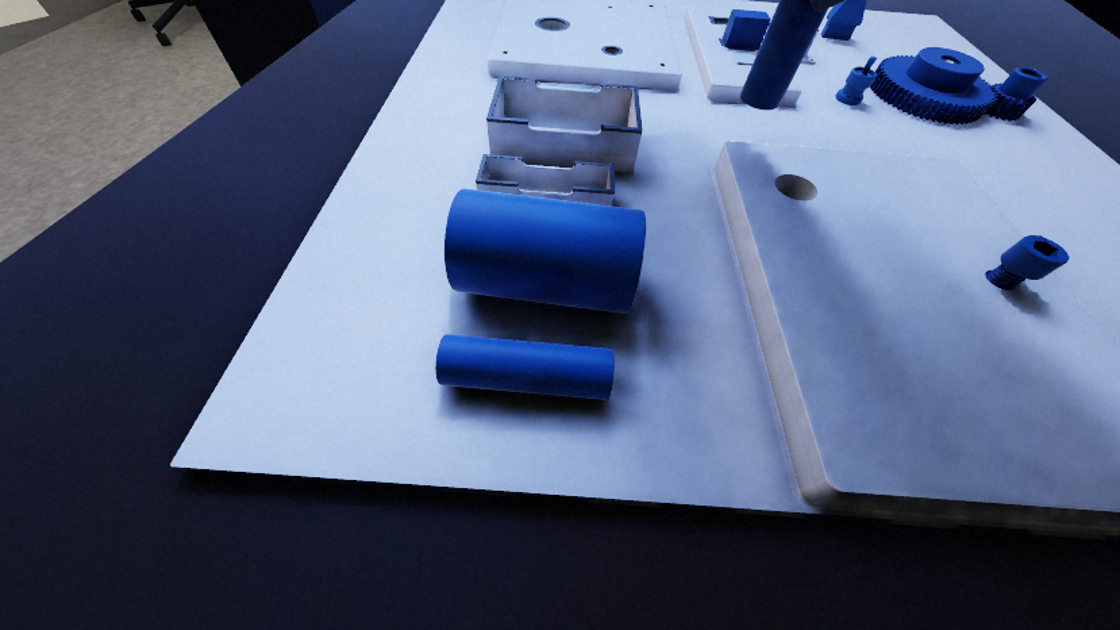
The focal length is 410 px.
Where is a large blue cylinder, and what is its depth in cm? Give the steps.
Pixel: (476, 253)
Opposite edges: (444, 238), (642, 263)
Apparent size = sqrt((642 - 444)**2 + (263 - 238)**2) = 200 px
Real size ~ 5.7 cm
Distance = focal length * real size / apparent size = 410 * 5.7 / 200 = 11.7 cm
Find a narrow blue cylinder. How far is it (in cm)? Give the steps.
Pixel: (504, 372)
Opposite edges: (436, 358), (613, 374)
Apparent size = sqrt((613 - 436)**2 + (374 - 358)**2) = 178 px
Real size ~ 4.9 cm
Distance = focal length * real size / apparent size = 410 * 4.9 / 178 = 11.3 cm
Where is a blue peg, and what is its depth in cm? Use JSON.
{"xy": [777, 77], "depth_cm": 15.0}
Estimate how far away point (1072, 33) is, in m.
0.334
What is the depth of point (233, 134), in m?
0.200
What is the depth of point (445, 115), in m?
0.207
